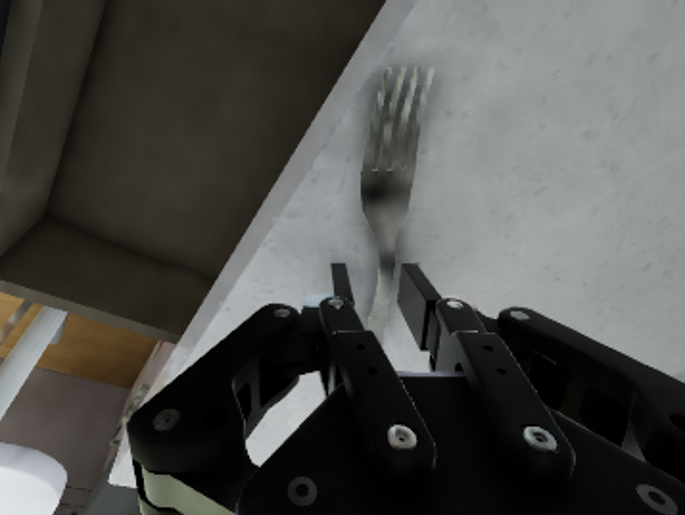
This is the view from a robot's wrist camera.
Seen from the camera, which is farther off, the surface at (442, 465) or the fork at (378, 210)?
The more distant is the fork at (378, 210).
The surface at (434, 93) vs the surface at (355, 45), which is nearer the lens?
The surface at (434, 93), by the look of it.
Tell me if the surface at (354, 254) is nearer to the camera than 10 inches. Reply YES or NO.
YES
